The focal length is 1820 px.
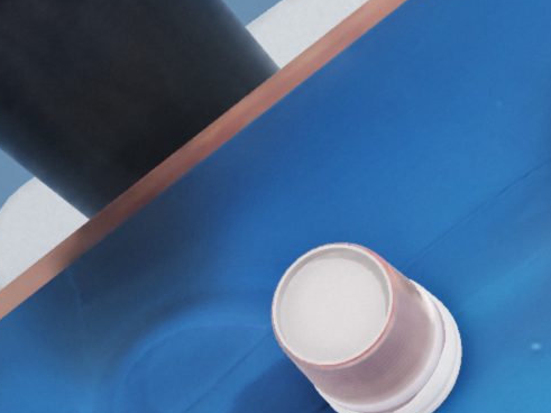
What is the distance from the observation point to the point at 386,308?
2.207ft

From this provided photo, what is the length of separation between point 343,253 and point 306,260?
0.047 feet

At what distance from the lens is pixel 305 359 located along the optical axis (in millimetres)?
671

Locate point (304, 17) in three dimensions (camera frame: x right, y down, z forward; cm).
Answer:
(2.2, -14.5, 139.3)

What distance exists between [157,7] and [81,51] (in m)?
0.048

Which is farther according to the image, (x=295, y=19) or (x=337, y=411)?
(x=295, y=19)

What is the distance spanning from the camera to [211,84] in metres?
0.866

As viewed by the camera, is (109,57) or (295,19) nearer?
(109,57)

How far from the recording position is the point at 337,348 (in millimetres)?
674

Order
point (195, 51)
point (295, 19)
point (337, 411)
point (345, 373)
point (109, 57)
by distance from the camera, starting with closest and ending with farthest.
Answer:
point (345, 373) < point (337, 411) < point (109, 57) < point (195, 51) < point (295, 19)

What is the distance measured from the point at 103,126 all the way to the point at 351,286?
7.61 inches

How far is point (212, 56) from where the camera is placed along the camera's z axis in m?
0.863

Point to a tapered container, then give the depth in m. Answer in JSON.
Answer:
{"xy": [368, 363], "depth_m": 0.668}

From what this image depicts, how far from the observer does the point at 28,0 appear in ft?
2.429

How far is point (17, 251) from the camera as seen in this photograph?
141.0cm

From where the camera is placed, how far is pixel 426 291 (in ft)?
2.356

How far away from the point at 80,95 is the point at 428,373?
0.690ft

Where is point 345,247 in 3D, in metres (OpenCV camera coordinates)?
(0.026, 0.015, 0.682)
